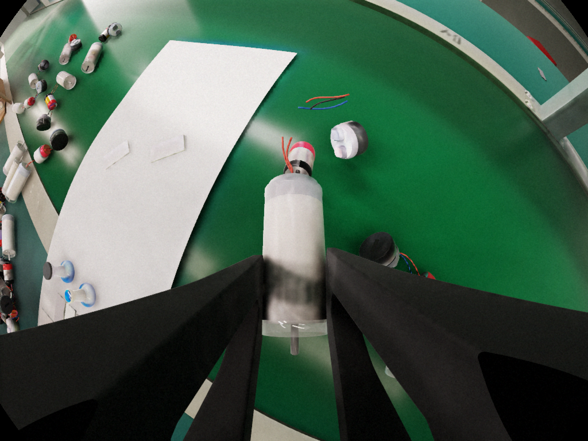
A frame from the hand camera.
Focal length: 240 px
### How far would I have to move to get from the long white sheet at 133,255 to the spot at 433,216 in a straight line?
approximately 21.6 cm

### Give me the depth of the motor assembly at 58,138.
approximately 15.3 cm

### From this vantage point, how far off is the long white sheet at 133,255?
approximately 14.1 cm

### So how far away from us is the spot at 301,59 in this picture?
approximately 18.1 cm

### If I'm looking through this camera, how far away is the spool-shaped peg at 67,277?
approximately 13.0 cm

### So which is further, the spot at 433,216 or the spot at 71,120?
the spot at 71,120

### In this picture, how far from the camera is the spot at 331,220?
approximately 15.2 cm

